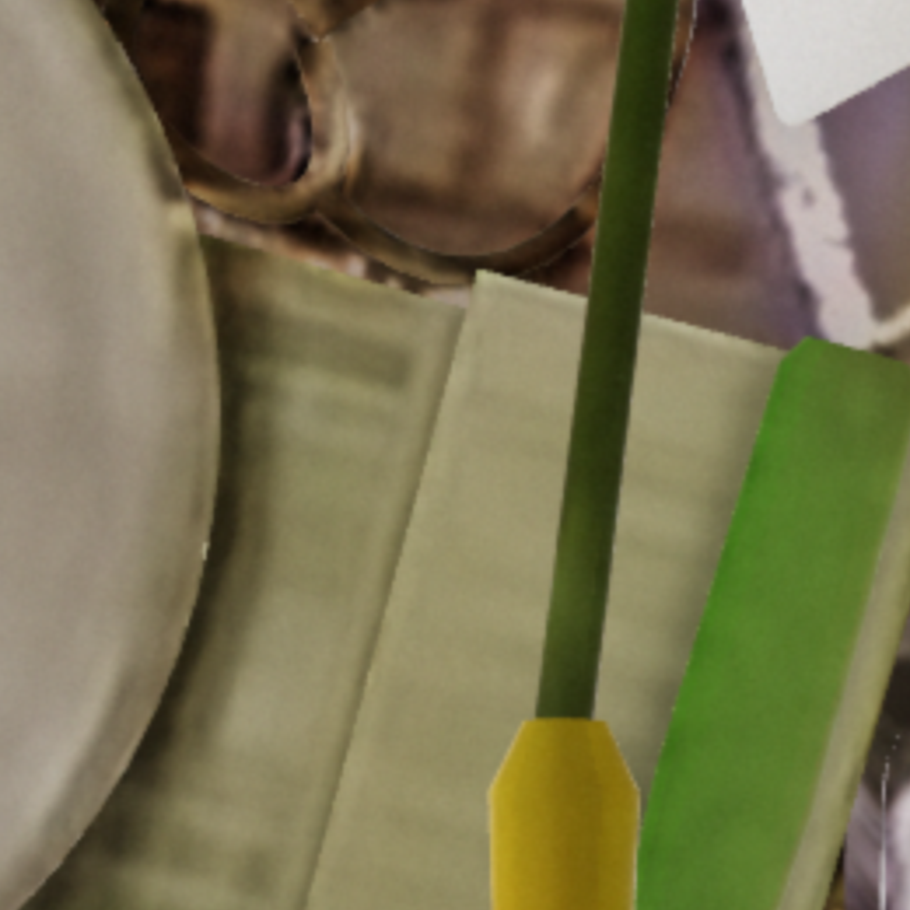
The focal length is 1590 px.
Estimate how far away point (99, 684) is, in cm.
16.1
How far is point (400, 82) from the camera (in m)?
0.190
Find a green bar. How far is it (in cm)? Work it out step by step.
Location: (754, 743)
Opposite edges: (661, 742), (818, 787)
Size in the image = √((818 − 661)² + (787 − 742)²) = 163 px
Physical size ≈ 1.7 cm
Distance from the camera = focal length × physical size / size in the image = 1590 × 1.7 / 163 = 16.6 cm
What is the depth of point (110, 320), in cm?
15.9
